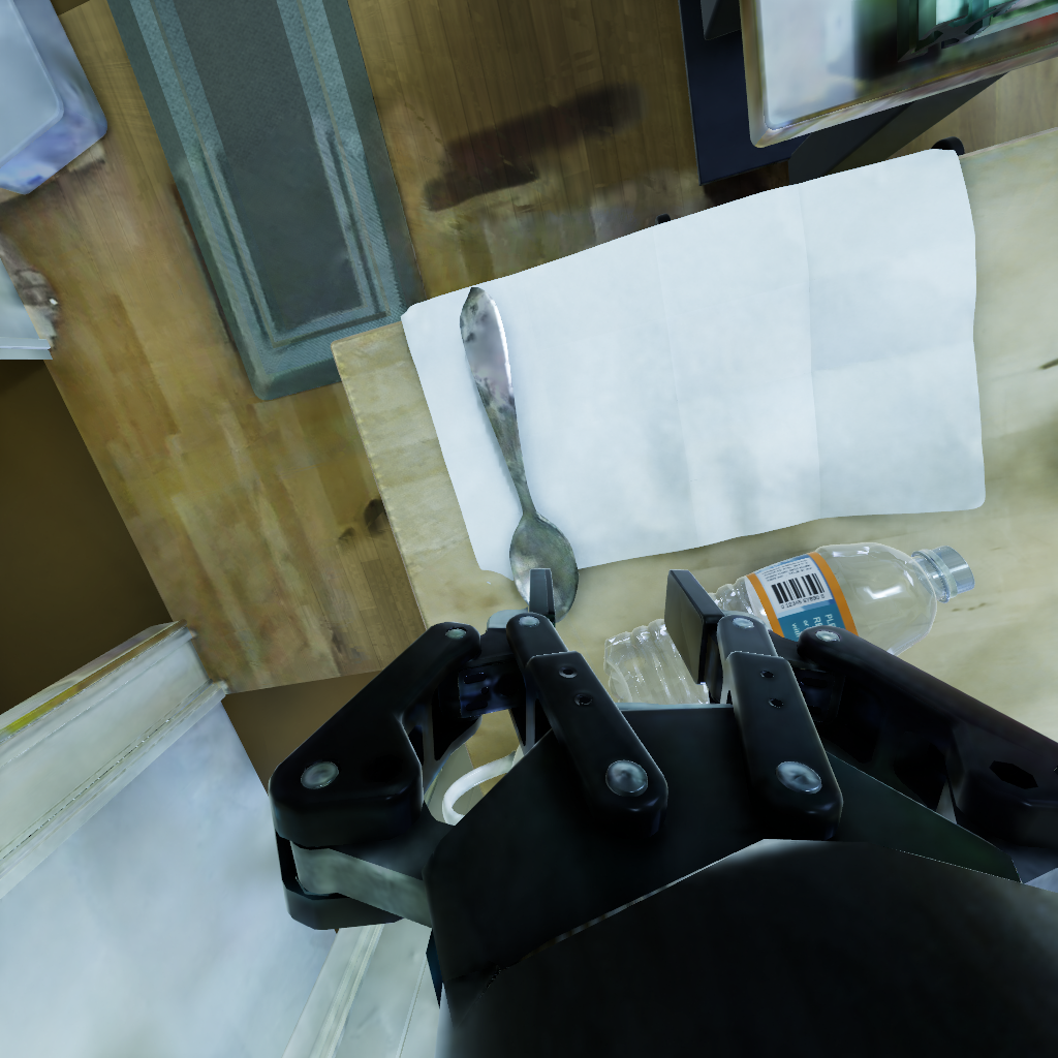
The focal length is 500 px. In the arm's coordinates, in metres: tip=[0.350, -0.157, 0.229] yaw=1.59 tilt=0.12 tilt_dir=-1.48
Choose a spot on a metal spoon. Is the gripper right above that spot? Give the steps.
Metal spoon: at (499, 403)
Spot straight below the gripper: (600, 499)
Gap right in the image: about -0.059 m
Gap up in the image: about 0.055 m
Image right, in the arm's axes = (cos(yaw), sin(yaw)) = (cos(1.59), sin(1.59)) = (-0.019, 1.000)
Image up, in the arm's axes = (-sin(yaw), cos(yaw)) = (-1.000, -0.019)
Move = gap right * image right + gap up * image up = -0.059 * (-0.019, 1.000) + 0.055 * (-1.000, -0.019) = (-0.054, -0.060) m
New position = tip + move = (0.350, -0.157) + (-0.054, -0.060) = (0.296, -0.217) m
Distance to move = sqrt((-0.054)^2 + (-0.060)^2) = 0.081 m
Lined up (within 0.02 m)? 0.081 >= 0.02, so no
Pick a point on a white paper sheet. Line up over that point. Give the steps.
White paper sheet: at (845, 353)
Spot straight below the gripper: (600, 499)
Gap right in the image: about 0.121 m
Gap up in the image: about 0.083 m
Image right, in the arm's axes = (cos(yaw), sin(yaw)) = (cos(1.59), sin(1.59)) = (-0.019, 1.000)
Image up, in the arm's axes = (-sin(yaw), cos(yaw)) = (-1.000, -0.019)
Move = gap right * image right + gap up * image up = 0.121 * (-0.019, 1.000) + 0.083 * (-1.000, -0.019) = (-0.085, 0.119) m
New position = tip + move = (0.350, -0.157) + (-0.085, 0.119) = (0.265, -0.038) m
Distance to move = sqrt((-0.085)^2 + 0.119^2) = 0.146 m
Lined up before moving (within 0.02 m)? 0.146 >= 0.02, so no
